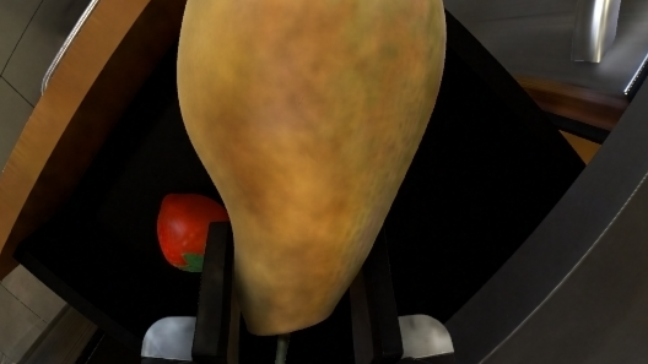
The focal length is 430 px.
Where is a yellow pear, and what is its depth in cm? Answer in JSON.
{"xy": [327, 16], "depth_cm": 6.7}
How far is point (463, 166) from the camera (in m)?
0.253
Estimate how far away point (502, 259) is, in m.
0.268
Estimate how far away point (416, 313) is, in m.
0.277
